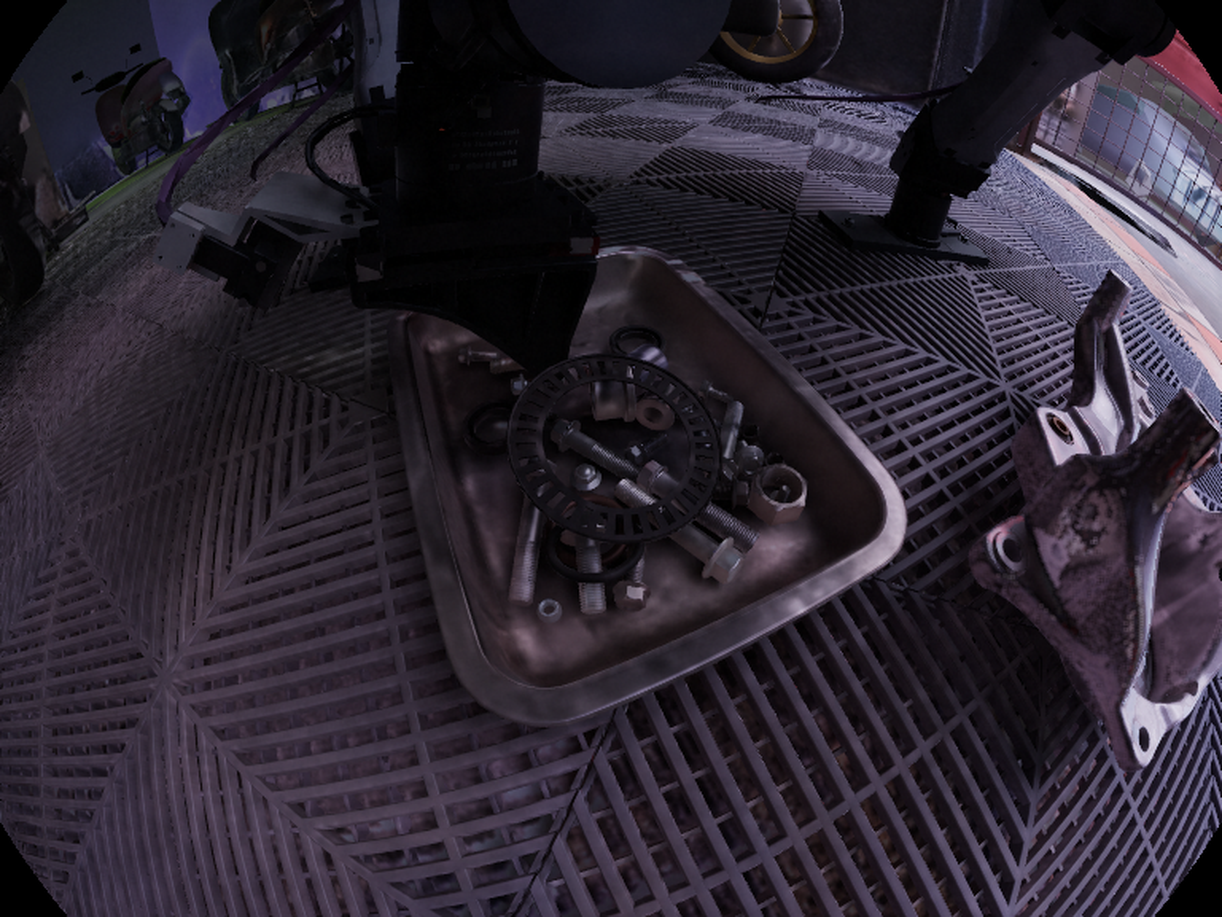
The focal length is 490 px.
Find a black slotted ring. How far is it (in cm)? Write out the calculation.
Location: (587, 360)
Edges: (507, 448), (721, 448)
Span in pixels = 721 - 507 = 214 px
True span: about 9.4 cm
Depth = focal length * true span / span in pixels = 490 * 9.4 / 214 = 21.5 cm
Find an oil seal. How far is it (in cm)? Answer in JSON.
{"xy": [471, 438], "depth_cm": 23.7}
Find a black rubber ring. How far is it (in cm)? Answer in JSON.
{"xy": [597, 577], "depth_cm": 17.9}
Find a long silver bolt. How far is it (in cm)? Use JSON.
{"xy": [525, 596], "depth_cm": 18.3}
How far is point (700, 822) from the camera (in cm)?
13.8
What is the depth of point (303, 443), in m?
0.257
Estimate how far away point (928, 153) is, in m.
0.314
